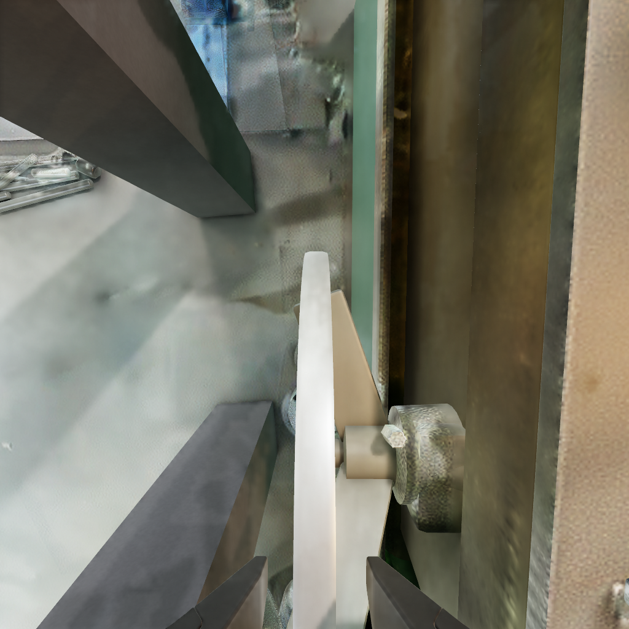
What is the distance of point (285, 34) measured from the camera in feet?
2.70

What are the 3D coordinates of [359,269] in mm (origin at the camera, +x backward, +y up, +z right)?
(-751, 94, 93)

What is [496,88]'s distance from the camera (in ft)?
0.55

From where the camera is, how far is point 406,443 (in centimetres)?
22.6

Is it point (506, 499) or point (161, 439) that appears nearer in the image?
point (506, 499)

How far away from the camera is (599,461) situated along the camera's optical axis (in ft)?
0.41

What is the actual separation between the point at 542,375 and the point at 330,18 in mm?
976

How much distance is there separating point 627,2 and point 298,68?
87.0 cm

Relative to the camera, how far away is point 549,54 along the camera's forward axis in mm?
129

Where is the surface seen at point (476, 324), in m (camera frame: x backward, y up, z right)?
(-0.188, -0.005, 0.084)

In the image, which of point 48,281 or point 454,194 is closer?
point 454,194

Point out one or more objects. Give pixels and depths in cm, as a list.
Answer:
- large silver handwheel [325, 601]: 11.4 cm

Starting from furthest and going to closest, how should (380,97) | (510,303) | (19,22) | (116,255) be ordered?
(116,255) → (380,97) → (19,22) → (510,303)

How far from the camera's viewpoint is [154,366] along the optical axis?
35.53 inches

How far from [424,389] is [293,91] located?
793mm

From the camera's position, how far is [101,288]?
887 mm

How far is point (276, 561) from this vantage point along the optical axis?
948mm

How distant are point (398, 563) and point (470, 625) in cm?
22.9
